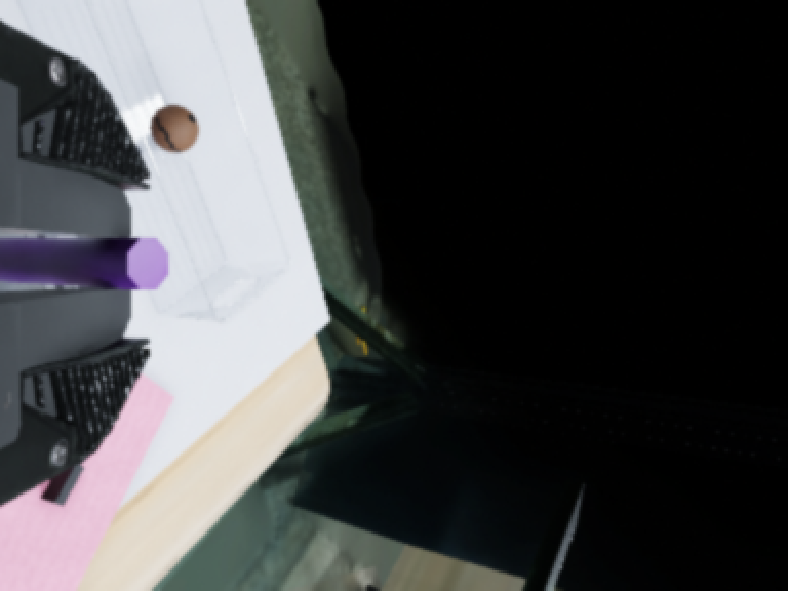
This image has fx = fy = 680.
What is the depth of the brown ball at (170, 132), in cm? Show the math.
Real size ≈ 3.5 cm
Edges: (158, 145), (190, 113)
Size in the image = sqrt((190 - 158)^2 + (145 - 113)^2) = 45 px
Distance from the camera = focal length * real size / size in the image = 680 * 3.5 / 45 = 52.9 cm
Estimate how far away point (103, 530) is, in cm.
50.3
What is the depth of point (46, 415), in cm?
13.9
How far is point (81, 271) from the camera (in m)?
0.187
